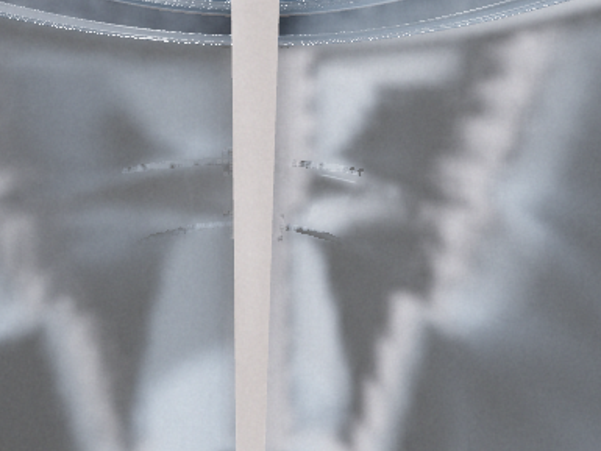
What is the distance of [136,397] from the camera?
0.085m

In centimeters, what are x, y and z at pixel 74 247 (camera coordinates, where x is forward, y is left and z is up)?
(5.9, 5.0, -0.5)

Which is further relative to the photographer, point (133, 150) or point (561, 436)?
point (133, 150)

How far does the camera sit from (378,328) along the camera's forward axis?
78mm

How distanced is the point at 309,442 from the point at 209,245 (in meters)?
0.086

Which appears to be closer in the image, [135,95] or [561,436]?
[561,436]

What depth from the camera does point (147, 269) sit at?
0.077m

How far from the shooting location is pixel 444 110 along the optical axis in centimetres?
6.4

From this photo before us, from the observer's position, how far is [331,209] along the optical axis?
0.084 metres

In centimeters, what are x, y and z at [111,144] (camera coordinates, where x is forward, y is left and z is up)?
(6.8, 4.9, 2.1)

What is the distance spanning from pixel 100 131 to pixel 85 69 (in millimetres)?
14

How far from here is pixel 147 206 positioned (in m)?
0.075

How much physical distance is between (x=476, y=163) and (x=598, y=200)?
0.022 metres

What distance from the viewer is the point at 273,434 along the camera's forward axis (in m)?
0.125

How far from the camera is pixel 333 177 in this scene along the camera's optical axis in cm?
8.6

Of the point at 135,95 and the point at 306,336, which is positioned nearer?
the point at 135,95

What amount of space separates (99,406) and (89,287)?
0.032 m
